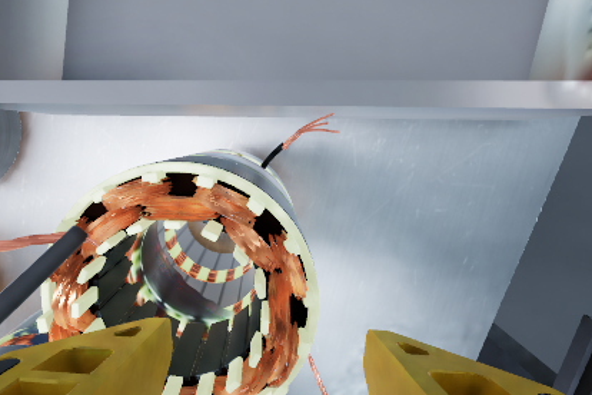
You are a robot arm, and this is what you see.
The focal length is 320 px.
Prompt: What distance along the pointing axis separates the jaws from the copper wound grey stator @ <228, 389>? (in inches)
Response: 0.7 in

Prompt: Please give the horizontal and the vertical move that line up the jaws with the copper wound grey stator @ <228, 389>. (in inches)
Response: 0.5 in left, 1.6 in down

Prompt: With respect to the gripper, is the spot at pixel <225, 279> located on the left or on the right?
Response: left

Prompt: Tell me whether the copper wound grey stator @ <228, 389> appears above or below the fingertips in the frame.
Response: below

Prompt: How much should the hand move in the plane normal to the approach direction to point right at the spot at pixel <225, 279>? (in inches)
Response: 1.2 in left, 2.6 in down

